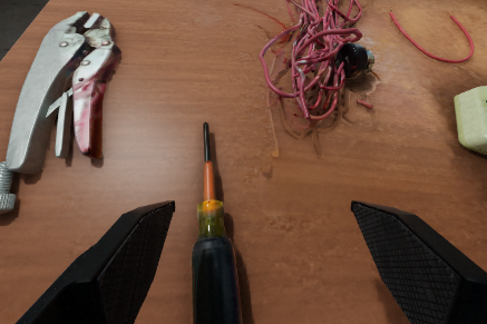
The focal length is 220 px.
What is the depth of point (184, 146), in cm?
18.0
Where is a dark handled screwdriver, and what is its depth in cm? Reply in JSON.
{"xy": [211, 318], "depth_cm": 10.4}
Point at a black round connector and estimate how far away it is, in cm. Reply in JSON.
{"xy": [357, 68], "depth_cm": 21.3}
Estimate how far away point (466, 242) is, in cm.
15.8
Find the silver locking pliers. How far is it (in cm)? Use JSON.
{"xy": [71, 54], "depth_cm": 20.8}
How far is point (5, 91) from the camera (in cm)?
19.4
